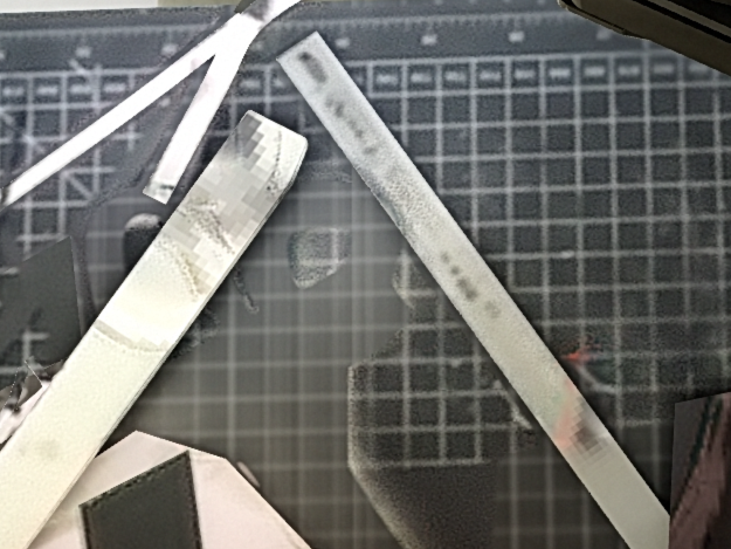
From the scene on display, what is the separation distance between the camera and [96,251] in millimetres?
1150

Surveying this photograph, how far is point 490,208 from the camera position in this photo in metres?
1.14

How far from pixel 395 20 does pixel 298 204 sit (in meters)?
0.06

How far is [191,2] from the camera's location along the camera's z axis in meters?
1.78

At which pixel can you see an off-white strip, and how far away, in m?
(181, 268), 1.141 m

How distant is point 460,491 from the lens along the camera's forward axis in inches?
44.19

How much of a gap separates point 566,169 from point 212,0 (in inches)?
25.55

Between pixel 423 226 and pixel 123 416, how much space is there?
0.10 metres

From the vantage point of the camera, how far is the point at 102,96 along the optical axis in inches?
45.76

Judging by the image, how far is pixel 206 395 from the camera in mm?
1136

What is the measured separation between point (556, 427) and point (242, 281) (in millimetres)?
99

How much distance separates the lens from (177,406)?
44.73 inches

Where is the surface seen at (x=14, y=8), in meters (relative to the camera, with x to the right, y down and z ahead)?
(-0.172, -0.130, 1.985)

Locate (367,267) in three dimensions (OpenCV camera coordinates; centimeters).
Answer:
(0.1, -0.2, 114.2)

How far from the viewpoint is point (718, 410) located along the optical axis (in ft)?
3.66
